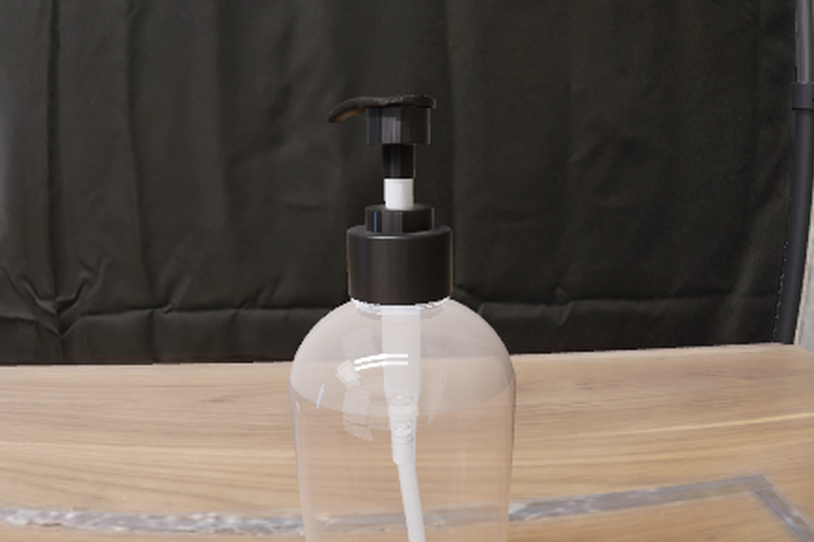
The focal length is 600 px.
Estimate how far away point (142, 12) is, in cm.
46.1
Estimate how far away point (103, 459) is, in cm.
36.8
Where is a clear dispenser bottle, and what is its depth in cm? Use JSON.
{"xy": [386, 477], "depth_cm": 15.6}
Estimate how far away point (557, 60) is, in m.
0.501
